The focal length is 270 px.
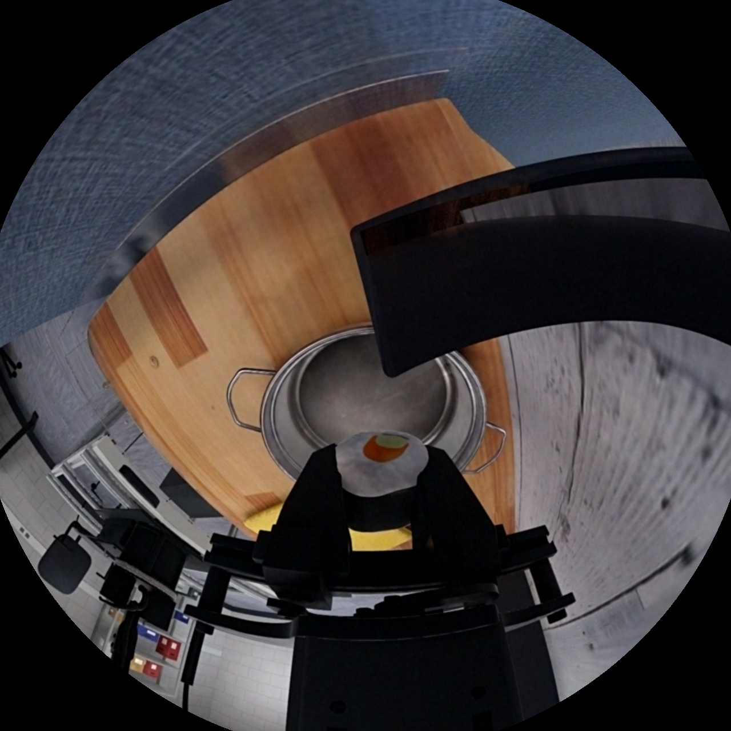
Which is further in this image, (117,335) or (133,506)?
(133,506)

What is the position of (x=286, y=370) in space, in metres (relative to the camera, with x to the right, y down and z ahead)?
(-0.031, 0.002, 0.102)

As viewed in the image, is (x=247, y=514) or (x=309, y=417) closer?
(x=309, y=417)

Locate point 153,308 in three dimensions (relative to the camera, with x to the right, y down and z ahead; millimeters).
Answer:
(-119, -32, 115)

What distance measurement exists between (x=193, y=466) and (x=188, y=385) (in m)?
0.08

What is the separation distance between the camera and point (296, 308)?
0.12m

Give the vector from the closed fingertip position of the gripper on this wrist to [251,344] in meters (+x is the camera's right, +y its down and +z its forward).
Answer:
(-0.061, -0.048, 0.030)

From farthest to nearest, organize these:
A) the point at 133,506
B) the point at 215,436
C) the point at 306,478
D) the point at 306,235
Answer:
the point at 133,506, the point at 215,436, the point at 306,235, the point at 306,478

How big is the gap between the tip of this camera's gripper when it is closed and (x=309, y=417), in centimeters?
5.8

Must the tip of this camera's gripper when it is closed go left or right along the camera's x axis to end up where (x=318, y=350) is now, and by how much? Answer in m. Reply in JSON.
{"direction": "left", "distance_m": 0.027}

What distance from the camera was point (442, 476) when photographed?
0.242 feet

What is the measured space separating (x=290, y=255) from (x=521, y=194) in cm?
10.9

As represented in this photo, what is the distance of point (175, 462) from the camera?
6.64 inches

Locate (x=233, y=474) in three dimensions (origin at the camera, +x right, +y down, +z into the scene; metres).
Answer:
(-0.097, 0.080, 0.169)

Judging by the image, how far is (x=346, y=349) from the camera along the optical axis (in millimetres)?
124

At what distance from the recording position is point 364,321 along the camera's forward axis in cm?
12.0

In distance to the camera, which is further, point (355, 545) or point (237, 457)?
point (355, 545)

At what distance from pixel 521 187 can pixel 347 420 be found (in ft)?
0.48

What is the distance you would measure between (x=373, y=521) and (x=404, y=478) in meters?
0.02

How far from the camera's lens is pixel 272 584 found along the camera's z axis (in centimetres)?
4.4

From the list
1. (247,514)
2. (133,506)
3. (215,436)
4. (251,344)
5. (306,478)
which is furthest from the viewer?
(133,506)

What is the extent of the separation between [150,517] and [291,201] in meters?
0.37

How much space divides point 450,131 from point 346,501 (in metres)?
0.15

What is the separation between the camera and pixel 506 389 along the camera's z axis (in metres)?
0.14

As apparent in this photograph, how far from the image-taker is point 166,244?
0.10 m

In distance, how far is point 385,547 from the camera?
0.20 m

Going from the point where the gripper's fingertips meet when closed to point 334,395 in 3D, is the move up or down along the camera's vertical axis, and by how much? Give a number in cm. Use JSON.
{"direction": "up", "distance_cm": 2.2}
